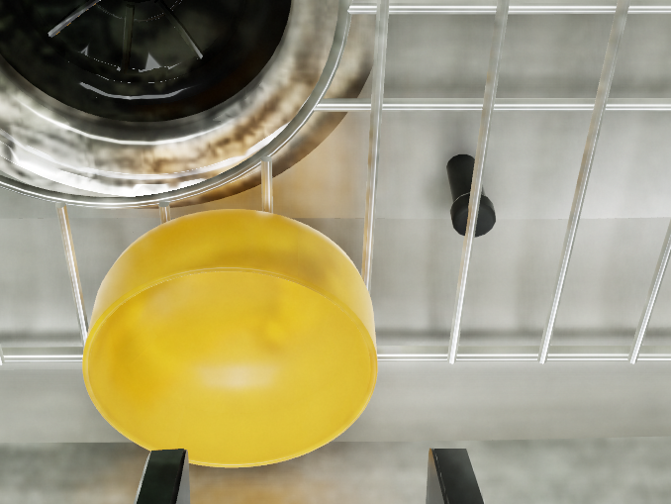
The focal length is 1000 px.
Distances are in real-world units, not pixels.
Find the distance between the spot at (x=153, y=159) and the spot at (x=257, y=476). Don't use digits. Ten centimetres.
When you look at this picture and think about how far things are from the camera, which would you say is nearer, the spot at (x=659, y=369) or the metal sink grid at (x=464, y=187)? The metal sink grid at (x=464, y=187).
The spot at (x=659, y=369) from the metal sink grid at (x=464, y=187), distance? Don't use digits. Ten centimetres.
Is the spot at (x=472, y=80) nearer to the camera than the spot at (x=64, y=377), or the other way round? The spot at (x=472, y=80).
